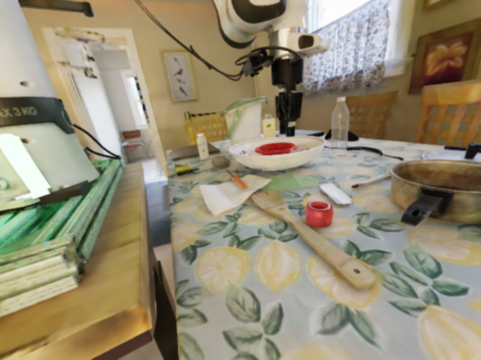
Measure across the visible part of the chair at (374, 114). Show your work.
True size ≈ 30.1 cm
Opposite edges: (372, 93), (377, 134)
Apparent size = √((377 - 372)² + (134 - 93)²) = 41 px
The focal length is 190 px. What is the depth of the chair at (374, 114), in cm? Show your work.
Depth = focal length × true size / apparent size = 190 × 30.1 / 41 = 139.5 cm
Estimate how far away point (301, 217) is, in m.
0.35
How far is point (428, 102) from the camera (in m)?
0.86
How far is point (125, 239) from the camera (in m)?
0.23
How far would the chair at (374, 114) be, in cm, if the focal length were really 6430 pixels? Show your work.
Depth = focal length × true size / apparent size = 6430 × 30.1 / 41 = 4720.6 cm
